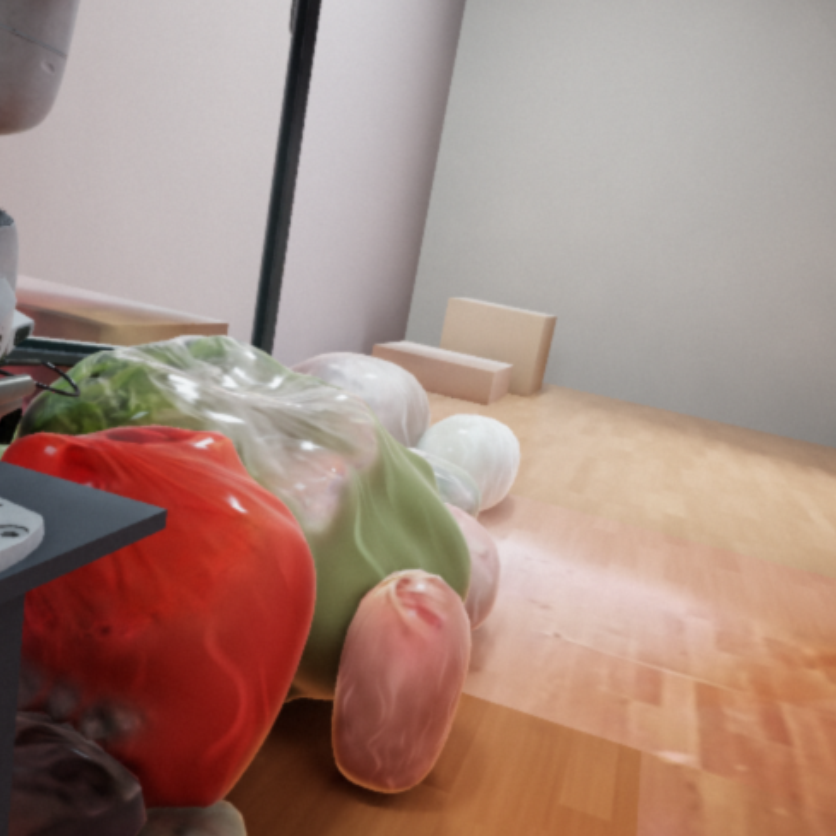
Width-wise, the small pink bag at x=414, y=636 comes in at 14 cm.
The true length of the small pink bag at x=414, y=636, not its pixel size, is 25 cm.
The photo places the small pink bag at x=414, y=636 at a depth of 85 cm.
